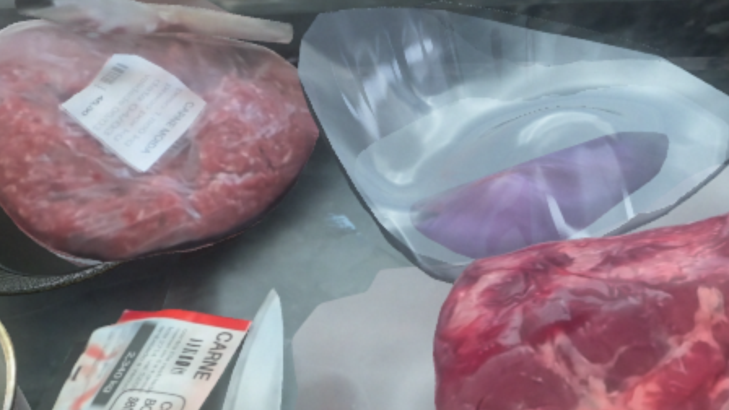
Find the distance between the translucent plastic bag near (513,168) and the spot at (124,209).
1) 231 mm 2) 421 mm
1) 231 mm
Checking: how far is the translucent plastic bag near (513,168) from my camera right now?
1) 766 mm 2) 198 mm 3) 390 mm 4) 101 mm
1) 766 mm
I need to know: is the spot at (510,383) over 400 mm from the camera?
1) No 2) Yes
2) Yes
Distance from the spot at (158,36) to the spot at (680,314)?
1) 1566 mm 2) 195 mm 3) 391 mm 4) 782 mm
3) 391 mm
Give me the range from the camera to the spot at (88,207).
1) 409 mm 2) 829 mm
2) 829 mm
What is the depth value of the spot at (124,209)?
1) 294 mm 2) 175 mm 3) 830 mm 4) 494 mm
3) 830 mm
Which of the spot at (199,43) and the spot at (680,314) is the camera farther from?
1) the spot at (680,314) 2) the spot at (199,43)
2) the spot at (199,43)
how far apart the spot at (510,383) and the spot at (199,43)
1) 87 mm 2) 44 mm 3) 173 mm 4) 345 mm
4) 345 mm
